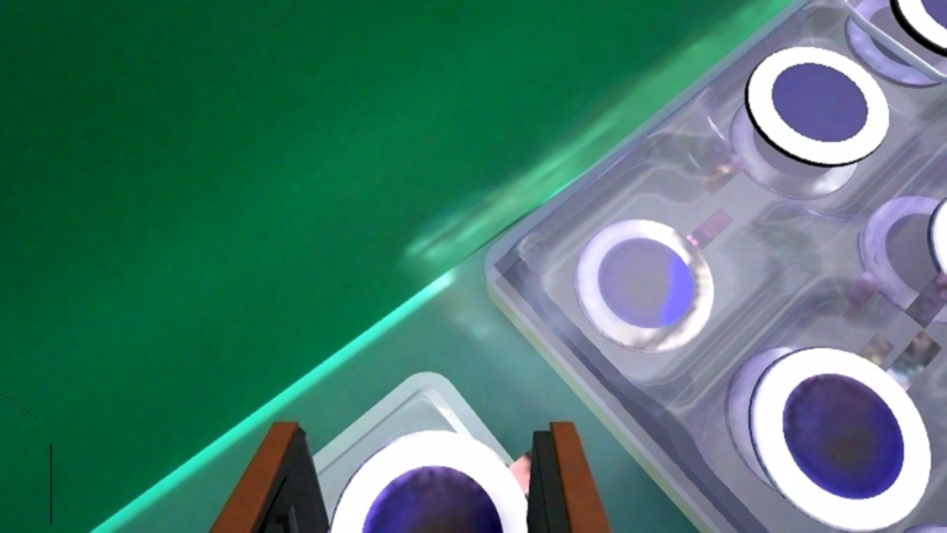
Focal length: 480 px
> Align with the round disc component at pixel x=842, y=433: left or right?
Right for the round disc component at pixel x=842, y=433.
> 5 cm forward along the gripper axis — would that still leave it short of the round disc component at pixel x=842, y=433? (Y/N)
N
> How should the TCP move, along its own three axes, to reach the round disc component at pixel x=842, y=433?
The gripper should go 9.8 cm right, 1.2 cm down and 2.2 cm forward.
